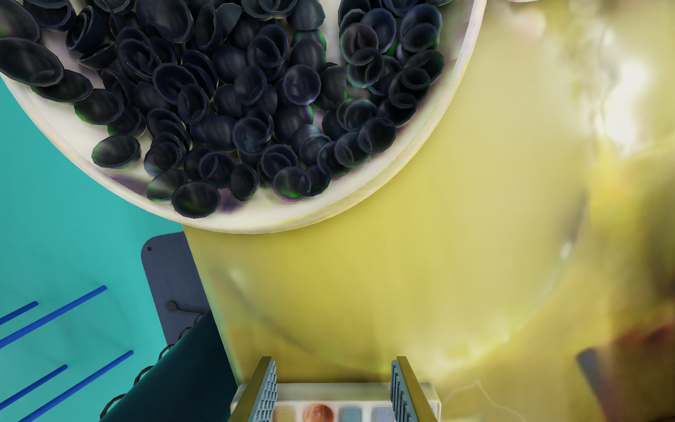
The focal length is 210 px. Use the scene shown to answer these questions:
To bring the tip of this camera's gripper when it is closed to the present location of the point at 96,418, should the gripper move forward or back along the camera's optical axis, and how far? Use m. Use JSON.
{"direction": "forward", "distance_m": 0.883}

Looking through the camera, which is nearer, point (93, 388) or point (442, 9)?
point (442, 9)

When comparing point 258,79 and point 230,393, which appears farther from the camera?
point 230,393

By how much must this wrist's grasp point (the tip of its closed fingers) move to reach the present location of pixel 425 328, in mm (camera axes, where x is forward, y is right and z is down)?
(8, 52, -19)

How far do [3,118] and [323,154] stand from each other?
1503mm

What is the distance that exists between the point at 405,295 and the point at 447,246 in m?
0.035

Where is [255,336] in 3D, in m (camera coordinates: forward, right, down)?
(0.119, -0.047, 0.072)

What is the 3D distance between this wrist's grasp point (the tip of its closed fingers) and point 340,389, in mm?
18

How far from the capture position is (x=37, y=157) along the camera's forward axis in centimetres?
82.7

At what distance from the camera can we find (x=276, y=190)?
0.283 ft

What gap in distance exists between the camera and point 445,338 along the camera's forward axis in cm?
12.0

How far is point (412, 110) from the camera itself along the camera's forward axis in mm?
80

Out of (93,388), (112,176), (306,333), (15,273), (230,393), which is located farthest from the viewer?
(93,388)

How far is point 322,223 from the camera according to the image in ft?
0.361

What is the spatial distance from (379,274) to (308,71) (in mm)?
103

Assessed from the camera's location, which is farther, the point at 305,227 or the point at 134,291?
the point at 134,291

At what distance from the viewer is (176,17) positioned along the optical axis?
0.086m

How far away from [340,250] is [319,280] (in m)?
0.021

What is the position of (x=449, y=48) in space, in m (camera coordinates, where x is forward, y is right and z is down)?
(0.079, 0.042, -0.062)

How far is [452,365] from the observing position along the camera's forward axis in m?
0.122

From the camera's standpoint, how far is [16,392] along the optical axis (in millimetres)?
972

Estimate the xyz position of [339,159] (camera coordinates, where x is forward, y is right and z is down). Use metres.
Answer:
(0.087, 0.001, -0.021)

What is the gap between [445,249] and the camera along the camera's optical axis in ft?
0.369

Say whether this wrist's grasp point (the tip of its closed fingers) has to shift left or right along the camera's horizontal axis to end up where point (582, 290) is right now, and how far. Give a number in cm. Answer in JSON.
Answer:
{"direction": "right", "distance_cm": 13.8}

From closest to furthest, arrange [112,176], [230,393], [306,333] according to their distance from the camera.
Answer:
[112,176] < [306,333] < [230,393]

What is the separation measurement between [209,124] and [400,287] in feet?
0.399

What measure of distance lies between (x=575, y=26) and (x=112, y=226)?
4.280ft
